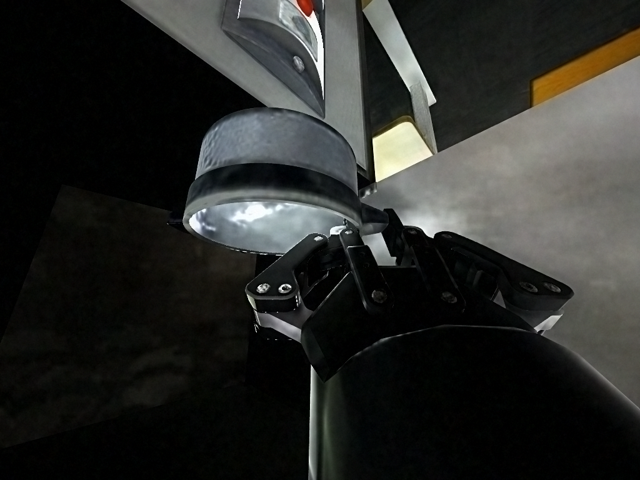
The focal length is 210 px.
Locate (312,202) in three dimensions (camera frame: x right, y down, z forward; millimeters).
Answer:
(-4, -19, 104)

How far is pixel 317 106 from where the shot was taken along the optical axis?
21.1cm

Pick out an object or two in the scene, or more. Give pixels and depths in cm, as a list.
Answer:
- grey pot (239, 181): 10.2 cm

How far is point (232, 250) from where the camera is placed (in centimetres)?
40.2

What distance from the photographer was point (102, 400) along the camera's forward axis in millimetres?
254

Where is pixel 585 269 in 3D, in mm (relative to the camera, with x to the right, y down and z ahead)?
(152, 17, 120)

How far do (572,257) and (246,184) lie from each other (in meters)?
0.190

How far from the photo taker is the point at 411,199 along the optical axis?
21.1cm

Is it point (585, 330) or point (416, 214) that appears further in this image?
point (416, 214)

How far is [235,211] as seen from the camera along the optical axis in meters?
0.196

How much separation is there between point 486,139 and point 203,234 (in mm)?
236

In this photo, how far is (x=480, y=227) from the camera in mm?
163

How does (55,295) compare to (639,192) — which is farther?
(55,295)

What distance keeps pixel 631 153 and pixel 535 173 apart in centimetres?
3.7

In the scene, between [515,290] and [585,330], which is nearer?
[515,290]

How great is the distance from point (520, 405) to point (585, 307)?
0.149 metres

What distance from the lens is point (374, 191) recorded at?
24.9 centimetres

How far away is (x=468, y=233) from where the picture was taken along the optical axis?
16.8 cm
